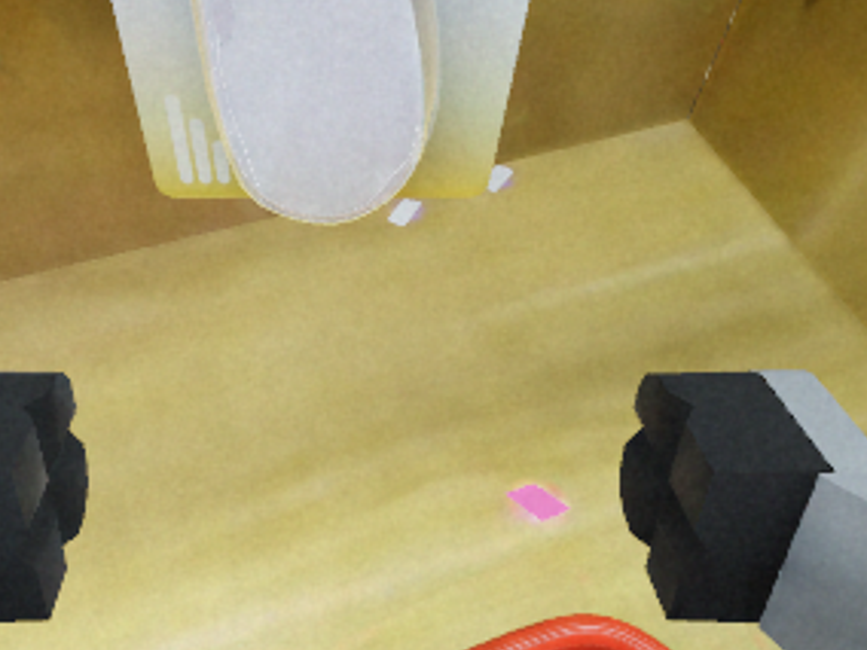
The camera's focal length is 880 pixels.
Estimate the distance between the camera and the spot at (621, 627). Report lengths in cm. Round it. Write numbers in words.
twenty-one centimetres
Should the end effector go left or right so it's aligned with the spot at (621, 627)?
right
